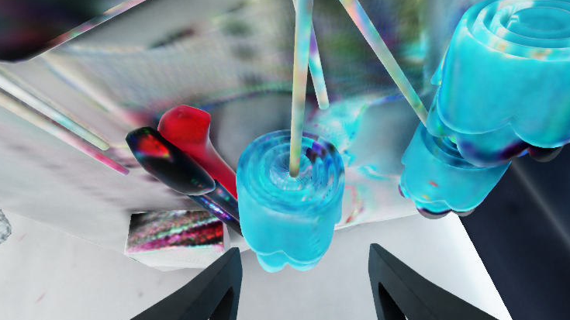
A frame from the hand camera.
Is it the paper rose at <291, 184> or the surface at <36, 36> that's farther from the camera?
Answer: the paper rose at <291, 184>
Is it the surface at <100, 27> or the surface at <551, 164> that's farther from the camera?
Answer: the surface at <551, 164>
Is it the surface at <135, 197> or the surface at <420, 61> that's farther from the camera?
Answer: the surface at <135, 197>
Is it the surface at <360, 215> or the surface at <544, 34> that's farther from the camera?
Answer: the surface at <360, 215>
how far between the surface at <100, 27> and the paper rose at <291, 184>
Answer: 7.9cm
